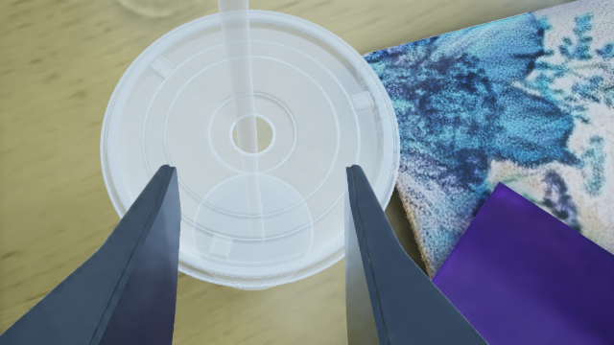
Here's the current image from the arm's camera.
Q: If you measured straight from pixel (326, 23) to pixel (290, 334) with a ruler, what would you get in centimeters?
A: Approx. 17.1 cm
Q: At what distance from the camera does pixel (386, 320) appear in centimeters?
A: Approx. 9.3 cm
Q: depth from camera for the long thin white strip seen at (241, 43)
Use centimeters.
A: Approx. 16.5 cm
